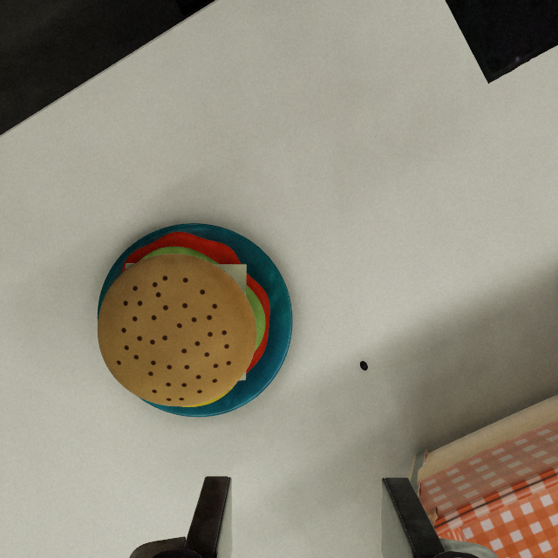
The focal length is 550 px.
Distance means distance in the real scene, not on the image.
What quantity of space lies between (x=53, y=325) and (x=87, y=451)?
7.0cm

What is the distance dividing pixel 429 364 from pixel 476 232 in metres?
0.073

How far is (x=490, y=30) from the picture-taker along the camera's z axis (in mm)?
278

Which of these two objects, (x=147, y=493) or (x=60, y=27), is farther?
(x=60, y=27)

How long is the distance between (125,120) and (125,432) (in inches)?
6.46

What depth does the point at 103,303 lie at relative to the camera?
0.762 ft

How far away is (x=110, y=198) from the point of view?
0.287 meters

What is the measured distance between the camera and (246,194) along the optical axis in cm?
28.6

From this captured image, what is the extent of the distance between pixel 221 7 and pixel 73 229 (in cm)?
13.6

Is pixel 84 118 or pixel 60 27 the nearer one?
pixel 84 118

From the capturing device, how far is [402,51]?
0.918 feet

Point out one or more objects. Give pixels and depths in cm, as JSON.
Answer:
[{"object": "toy hamburger", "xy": [180, 336], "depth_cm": 22.4}]

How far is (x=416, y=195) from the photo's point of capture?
285mm

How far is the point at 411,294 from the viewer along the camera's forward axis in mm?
289

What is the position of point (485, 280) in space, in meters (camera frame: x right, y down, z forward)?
(0.107, 0.001, 0.288)

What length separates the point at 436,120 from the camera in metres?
0.282

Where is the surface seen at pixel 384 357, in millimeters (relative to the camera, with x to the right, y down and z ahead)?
(56, 42, 292)
